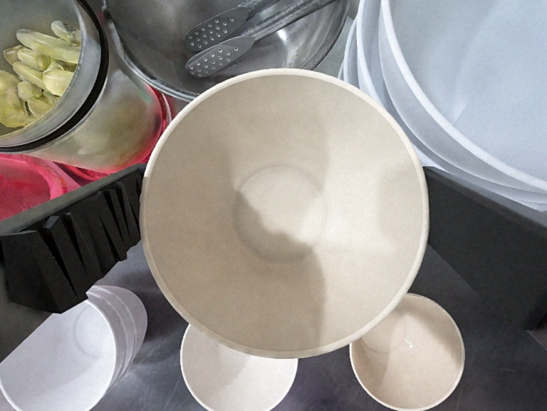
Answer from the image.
1. Give me the direct distance from the small white bowl near (134, 302) to the small cream bowl near (321, 255).
Options: 19.4 centimetres | 10.8 centimetres | 6.0 centimetres
19.4 centimetres
2. Let me check the distance from pixel (285, 348) to pixel (495, 40).
Options: 47.8 centimetres | 21.4 centimetres | 32.0 centimetres | 71.5 centimetres
21.4 centimetres
3. What depth would a depth sensor at the camera report for the small cream bowl near (321, 255)?
Options: 2.8 centimetres | 4.4 centimetres | 6.9 centimetres | 11.0 centimetres
11.0 centimetres
